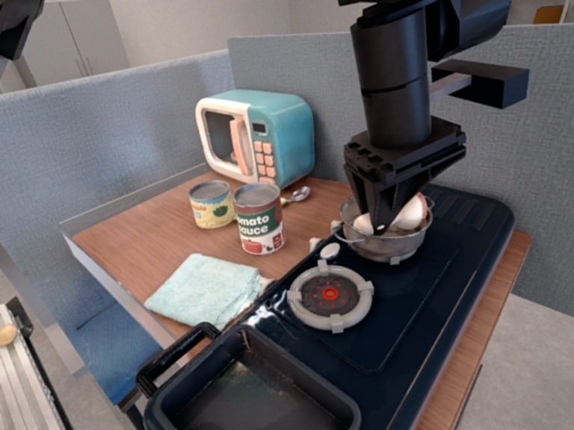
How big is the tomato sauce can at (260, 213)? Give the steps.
Physical size ≈ 10.5 cm
Edge pixels: (254, 182), (268, 254)
Size in pixels = √((268 − 254)² + (254 − 182)²) = 73 px
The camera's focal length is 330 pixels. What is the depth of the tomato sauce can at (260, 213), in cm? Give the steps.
Distance from the camera = focal length × physical size ÷ size in pixels = 330 × 10.5 ÷ 73 = 47.5 cm
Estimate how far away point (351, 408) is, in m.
0.237
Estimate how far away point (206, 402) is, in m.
0.280
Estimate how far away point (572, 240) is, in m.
0.426
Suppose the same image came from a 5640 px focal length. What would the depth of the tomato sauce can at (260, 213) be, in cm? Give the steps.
Distance from the camera = focal length × physical size ÷ size in pixels = 5640 × 10.5 ÷ 73 = 811.2 cm
